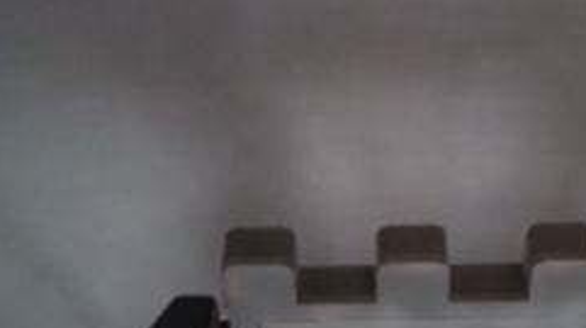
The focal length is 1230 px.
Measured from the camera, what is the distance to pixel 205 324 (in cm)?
11.8

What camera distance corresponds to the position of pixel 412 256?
0.11m

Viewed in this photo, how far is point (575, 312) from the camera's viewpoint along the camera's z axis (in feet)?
0.38

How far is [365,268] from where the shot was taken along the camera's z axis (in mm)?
119

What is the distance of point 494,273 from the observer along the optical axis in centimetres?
11.8

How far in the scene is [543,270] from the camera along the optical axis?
0.11 meters

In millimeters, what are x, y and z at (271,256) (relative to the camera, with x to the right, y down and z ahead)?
(-2, 9, 114)

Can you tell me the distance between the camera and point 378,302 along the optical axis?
0.380 feet

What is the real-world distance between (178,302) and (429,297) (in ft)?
0.08

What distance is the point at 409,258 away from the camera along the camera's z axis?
0.11 m

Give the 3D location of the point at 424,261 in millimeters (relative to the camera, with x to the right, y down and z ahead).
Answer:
(12, 9, 112)
